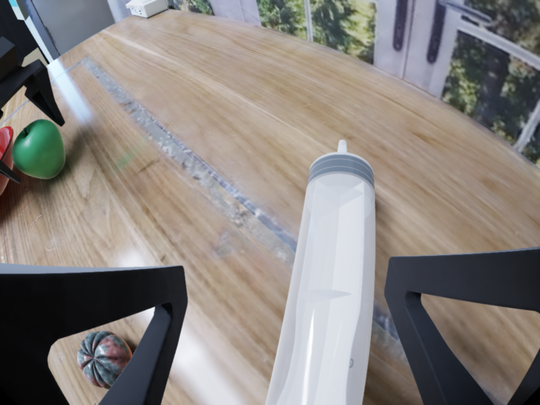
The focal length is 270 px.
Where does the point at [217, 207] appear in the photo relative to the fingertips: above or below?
The point at [217, 207] appears above the fingertips in the photo.
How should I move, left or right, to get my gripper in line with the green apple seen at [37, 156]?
My answer: left.
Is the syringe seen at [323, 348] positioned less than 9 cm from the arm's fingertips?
Yes
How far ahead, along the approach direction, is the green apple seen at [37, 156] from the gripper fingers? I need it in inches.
Roughly 5.6 in.
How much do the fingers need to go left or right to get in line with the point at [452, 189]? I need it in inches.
It comes to 6.0 in to the right.
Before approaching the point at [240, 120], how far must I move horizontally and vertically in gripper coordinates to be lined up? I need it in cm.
Aligning the claw with the point at [240, 120] in the gripper's frame takes 3.6 cm to the left and 7.3 cm up.
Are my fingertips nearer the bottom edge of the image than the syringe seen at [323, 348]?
No.
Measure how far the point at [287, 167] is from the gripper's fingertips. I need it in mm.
I'd put it at 156 mm.
